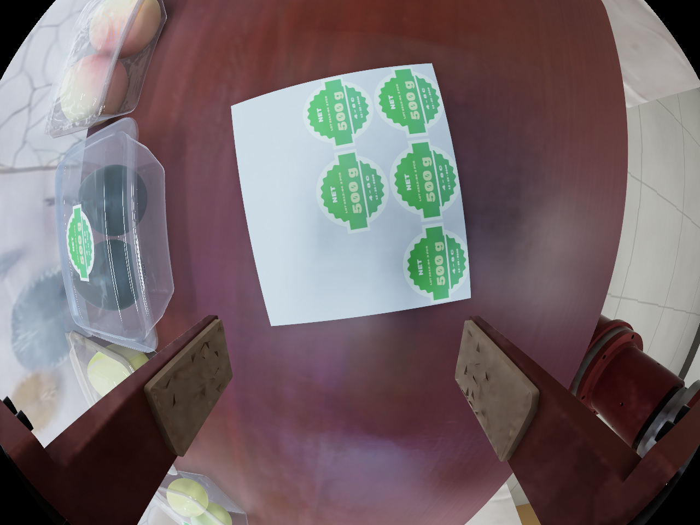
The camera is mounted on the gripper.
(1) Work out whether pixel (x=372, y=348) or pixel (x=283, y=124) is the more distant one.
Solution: pixel (x=372, y=348)
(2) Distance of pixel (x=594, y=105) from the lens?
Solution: roughly 0.147 m
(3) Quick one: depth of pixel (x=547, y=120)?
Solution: roughly 0.158 m
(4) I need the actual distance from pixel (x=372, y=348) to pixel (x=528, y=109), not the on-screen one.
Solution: roughly 0.231 m
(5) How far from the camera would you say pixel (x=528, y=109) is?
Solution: roughly 0.159 m
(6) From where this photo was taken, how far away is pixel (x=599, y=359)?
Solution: roughly 0.216 m
